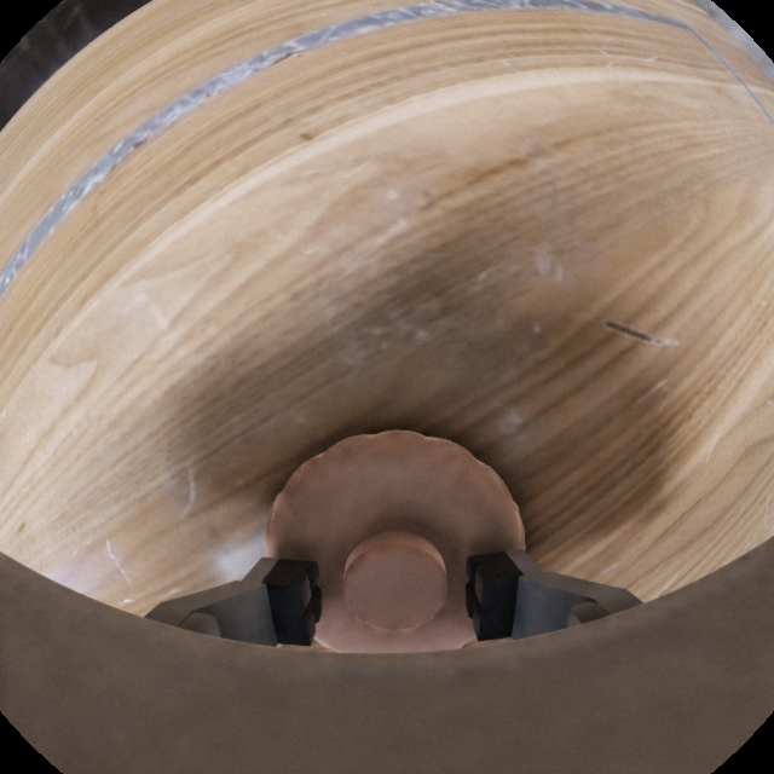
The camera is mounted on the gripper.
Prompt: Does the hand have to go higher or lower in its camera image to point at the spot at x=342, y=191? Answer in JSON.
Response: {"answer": "up"}

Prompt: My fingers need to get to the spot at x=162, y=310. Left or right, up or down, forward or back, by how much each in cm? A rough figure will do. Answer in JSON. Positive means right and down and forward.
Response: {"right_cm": -8, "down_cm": -8, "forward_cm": 2}

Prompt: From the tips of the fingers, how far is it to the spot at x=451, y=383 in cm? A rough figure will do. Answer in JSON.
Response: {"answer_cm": 6}

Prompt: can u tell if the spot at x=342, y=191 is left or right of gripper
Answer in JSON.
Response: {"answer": "left"}

